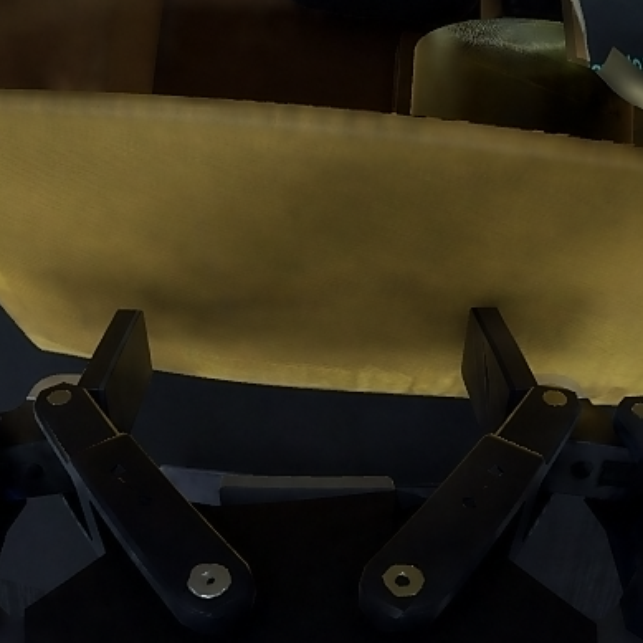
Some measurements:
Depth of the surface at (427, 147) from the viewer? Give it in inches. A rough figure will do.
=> 4 in.
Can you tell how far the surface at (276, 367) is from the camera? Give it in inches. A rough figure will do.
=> 7 in.
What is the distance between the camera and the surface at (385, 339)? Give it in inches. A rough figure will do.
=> 7 in.
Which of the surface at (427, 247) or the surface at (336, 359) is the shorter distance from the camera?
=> The surface at (427, 247).
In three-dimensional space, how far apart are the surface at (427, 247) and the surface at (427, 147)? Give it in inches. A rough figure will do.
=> 1 in.
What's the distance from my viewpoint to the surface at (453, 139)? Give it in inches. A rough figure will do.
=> 4 in.
